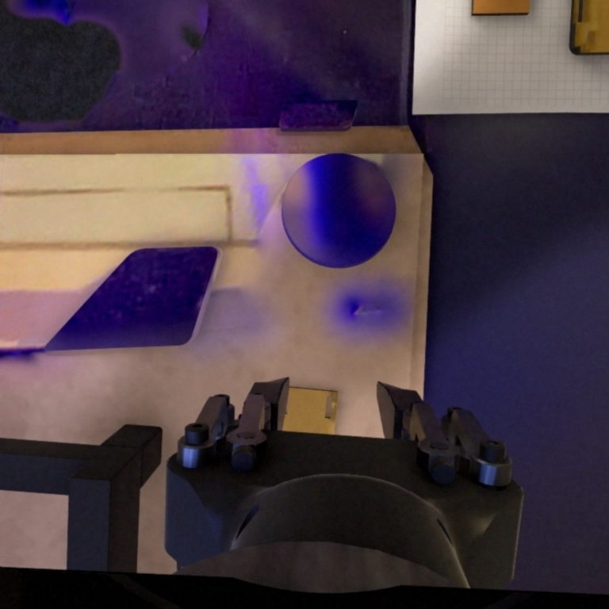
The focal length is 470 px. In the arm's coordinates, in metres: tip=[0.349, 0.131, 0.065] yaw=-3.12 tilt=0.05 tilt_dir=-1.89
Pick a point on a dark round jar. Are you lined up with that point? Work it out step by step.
Dark round jar: pixel (321, 212)
Spot straight below the gripper: (330, 366)
Error right in the picture ≈ -0.010 m
Error up in the picture ≈ 0.088 m
Picture right, in the arm's axes = (cos(yaw), sin(yaw)) = (cos(-3.12), sin(-3.12)) = (-1.000, -0.022)
Picture up, in the arm's axes = (-sin(yaw), cos(yaw)) = (0.022, -1.000)
Move = error right × picture right + error up × picture up = -0.010 × (-1.000, -0.022) + 0.088 × (0.022, -1.000) = (0.012, -0.088) m
Target = tip + move = (0.349, 0.131) + (0.012, -0.088) = (0.361, 0.043) m
Length of the move = √(0.012² + (-0.088)²) = 0.089 m
Lined up (within 0.02 m)? 0.089 ≥ 0.02, so no
